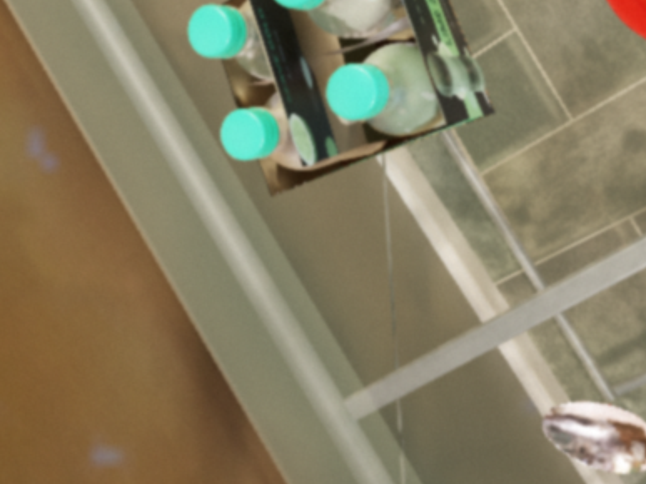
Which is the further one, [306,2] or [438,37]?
[438,37]

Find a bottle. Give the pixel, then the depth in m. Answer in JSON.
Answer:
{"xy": [413, 79], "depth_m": 0.443}

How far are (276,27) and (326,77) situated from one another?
0.053 meters

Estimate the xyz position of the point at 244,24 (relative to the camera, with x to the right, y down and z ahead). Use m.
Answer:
(-0.040, -0.110, 0.435)

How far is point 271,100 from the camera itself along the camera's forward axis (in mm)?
484

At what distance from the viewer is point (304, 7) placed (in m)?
0.414

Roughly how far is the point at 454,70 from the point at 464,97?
0.019 metres

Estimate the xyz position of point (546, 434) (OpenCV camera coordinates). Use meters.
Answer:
(0.137, 0.119, 0.549)

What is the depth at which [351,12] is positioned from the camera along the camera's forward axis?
451 mm

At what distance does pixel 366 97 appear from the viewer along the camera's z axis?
40.1cm

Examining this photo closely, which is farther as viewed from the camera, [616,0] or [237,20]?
[616,0]

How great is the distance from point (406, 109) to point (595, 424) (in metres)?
0.243

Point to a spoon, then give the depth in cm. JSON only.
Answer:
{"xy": [618, 449], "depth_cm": 55.1}

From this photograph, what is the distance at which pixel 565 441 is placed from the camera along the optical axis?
0.551m

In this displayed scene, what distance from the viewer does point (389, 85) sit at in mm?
414

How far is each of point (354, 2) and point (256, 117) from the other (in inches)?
3.20

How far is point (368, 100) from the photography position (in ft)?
1.316

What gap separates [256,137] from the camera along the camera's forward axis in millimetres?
427

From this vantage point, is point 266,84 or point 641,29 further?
point 266,84
